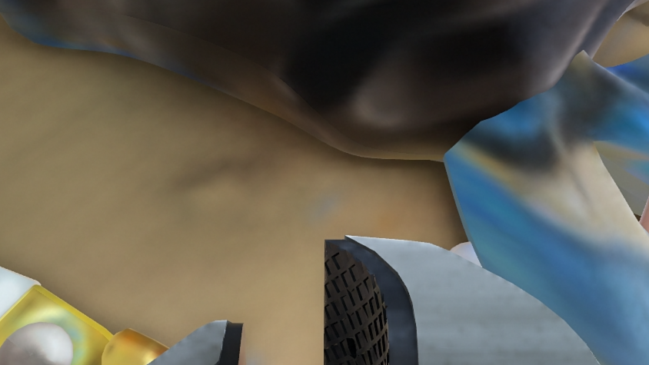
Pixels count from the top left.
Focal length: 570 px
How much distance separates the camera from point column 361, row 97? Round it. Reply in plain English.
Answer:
The distance from the camera to point column 361, row 97 is 0.13 metres.
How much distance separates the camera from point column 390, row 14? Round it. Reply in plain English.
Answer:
The distance from the camera to point column 390, row 14 is 0.11 metres.
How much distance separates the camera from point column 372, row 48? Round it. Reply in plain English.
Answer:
The distance from the camera to point column 372, row 48 is 0.12 metres.
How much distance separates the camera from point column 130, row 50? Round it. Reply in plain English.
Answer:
The distance from the camera to point column 130, row 50 is 0.16 metres.
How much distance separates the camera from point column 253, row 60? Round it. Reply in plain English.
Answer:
The distance from the camera to point column 253, row 60 is 0.13 metres.
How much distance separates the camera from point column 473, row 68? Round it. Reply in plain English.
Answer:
The distance from the camera to point column 473, row 68 is 0.11 metres.
